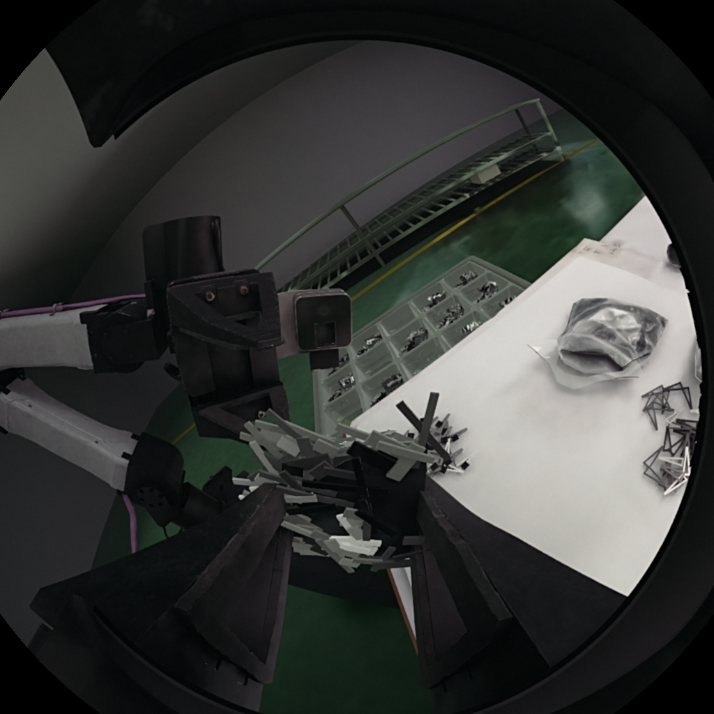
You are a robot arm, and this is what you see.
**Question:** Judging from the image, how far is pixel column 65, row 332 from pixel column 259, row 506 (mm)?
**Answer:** 282 mm

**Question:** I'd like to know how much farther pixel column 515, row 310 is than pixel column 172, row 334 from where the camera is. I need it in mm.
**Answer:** 174 mm

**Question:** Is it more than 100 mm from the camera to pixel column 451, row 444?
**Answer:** yep

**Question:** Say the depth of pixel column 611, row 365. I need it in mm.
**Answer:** 189 mm

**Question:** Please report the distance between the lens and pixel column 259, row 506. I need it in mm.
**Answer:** 64 mm

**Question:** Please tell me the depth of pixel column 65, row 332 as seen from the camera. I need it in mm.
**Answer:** 188 mm

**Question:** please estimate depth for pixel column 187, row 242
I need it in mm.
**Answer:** 210 mm

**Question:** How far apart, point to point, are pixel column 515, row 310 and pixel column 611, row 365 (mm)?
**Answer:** 162 mm

